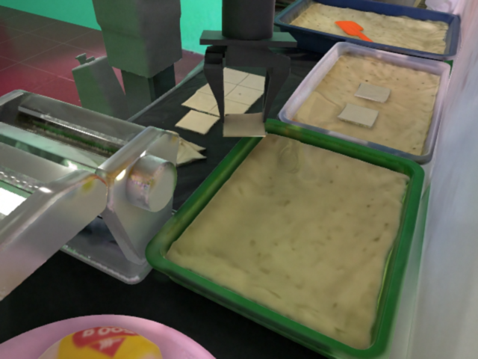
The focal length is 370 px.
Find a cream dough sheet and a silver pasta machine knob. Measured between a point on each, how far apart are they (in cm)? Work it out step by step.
Cream dough sheet: at (348, 112), depth: about 57.3 cm
Silver pasta machine knob: at (149, 170), depth: about 29.7 cm
Gap in the image plane: about 26.0 cm
Depth gap = 57.3 - 29.7 = 27.6 cm
Distance = sqrt(gap in the image plane^2 + depth gap^2) = sqrt(26.0^2 + 27.6^2) = 37.9 cm
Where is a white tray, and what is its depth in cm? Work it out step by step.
Pixel: (406, 119)
Opposite edges: (307, 74), (441, 116)
Size in the image = sqrt((441 - 307)^2 + (116 - 74)^2) = 140 px
Real size: about 21.0 cm
Distance from the camera = focal length * real size / size in the image = 370 * 21.0 / 140 = 55.5 cm
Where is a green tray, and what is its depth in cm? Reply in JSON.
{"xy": [288, 199], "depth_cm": 42.7}
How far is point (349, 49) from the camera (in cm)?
71.2
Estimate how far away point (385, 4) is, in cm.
88.9
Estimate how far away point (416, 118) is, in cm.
56.2
